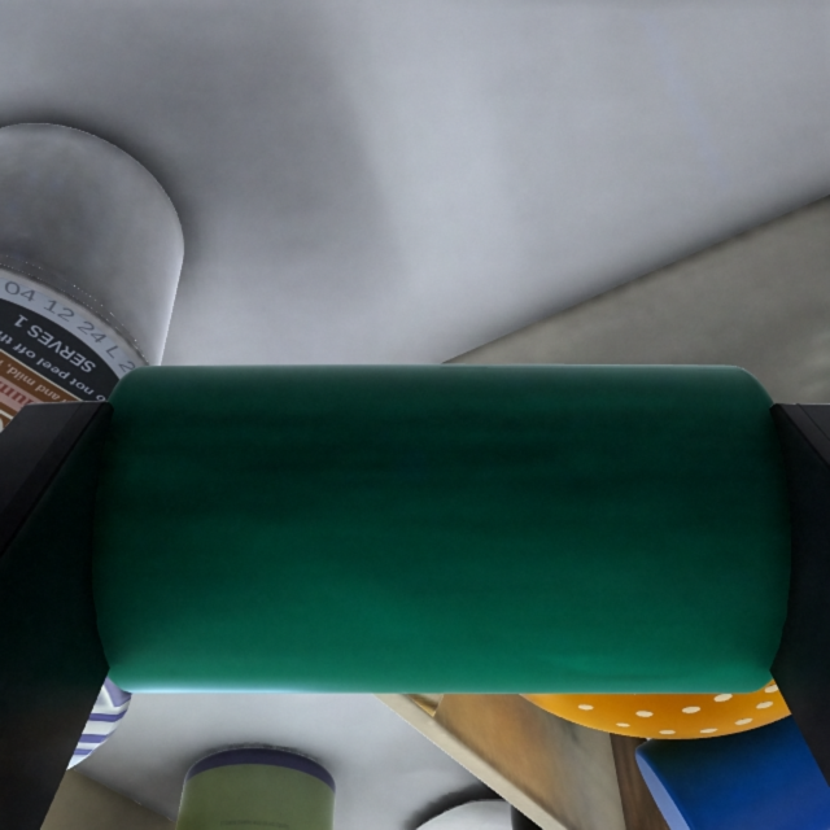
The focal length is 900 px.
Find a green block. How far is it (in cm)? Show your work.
Position in the image: (523, 470)
Edge pixels: (93, 529), (790, 529)
Apparent size = 790 − 93 = 697 px
Actual size ≈ 5.7 cm
Depth = focal length × actual size / apparent size = 900 × 5.7 / 697 = 7.4 cm
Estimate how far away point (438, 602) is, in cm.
7.4
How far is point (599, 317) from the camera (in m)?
0.158
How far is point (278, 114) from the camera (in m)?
0.139
